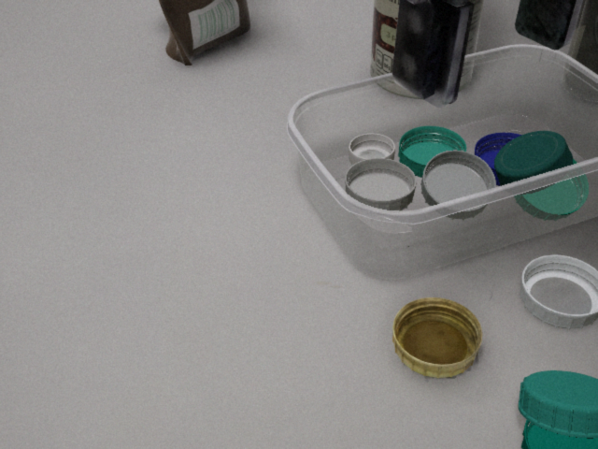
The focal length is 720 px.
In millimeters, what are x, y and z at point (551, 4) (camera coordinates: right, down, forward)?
(93, -81, 267)

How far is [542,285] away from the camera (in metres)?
0.36

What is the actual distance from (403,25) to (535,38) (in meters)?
0.08

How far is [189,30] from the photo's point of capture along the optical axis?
0.52 metres

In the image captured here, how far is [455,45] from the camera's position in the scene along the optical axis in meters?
0.23

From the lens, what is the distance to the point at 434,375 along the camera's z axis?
0.32 m

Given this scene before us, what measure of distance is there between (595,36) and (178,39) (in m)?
0.28

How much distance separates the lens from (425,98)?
0.24 meters

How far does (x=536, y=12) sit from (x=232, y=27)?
32.4cm

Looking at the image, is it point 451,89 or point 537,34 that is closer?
point 451,89

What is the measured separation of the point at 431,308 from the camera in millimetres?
349

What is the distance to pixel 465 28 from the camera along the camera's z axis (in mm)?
226

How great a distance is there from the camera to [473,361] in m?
0.33

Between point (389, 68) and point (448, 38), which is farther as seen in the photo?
point (389, 68)

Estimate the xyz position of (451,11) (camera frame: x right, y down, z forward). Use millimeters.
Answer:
(47, -65, 221)

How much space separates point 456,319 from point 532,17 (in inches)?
5.68

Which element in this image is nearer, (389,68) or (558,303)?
(558,303)
